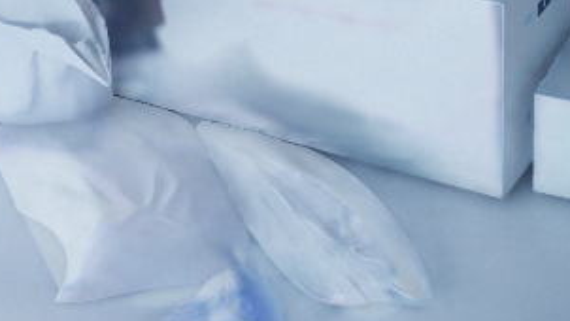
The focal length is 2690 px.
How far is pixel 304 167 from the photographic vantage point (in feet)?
7.085

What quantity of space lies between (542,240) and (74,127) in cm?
40.1

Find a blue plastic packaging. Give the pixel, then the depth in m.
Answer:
(244,312), 2.002 m

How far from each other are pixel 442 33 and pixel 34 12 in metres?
0.322

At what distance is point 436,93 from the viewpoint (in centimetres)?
208.6

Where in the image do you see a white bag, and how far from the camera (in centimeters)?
[34,17], 210.7 centimeters

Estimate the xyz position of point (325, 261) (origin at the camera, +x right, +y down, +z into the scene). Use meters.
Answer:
(0.031, 0.076, 2.028)

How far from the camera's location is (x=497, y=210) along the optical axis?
6.897 ft

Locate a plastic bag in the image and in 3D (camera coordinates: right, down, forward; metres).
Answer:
(102, 185), at (-0.143, 0.020, 2.110)

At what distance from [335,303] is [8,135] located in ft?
1.156

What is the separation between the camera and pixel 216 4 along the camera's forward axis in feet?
7.045

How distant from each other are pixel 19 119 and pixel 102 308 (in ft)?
0.835

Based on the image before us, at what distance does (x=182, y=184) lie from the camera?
2.107 m

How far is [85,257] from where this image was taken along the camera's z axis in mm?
2050

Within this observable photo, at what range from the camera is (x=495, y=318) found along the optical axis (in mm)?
1993

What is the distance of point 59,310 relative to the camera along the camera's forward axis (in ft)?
6.642

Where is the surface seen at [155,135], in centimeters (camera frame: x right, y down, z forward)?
(-10.5, -2.1, 218.7)
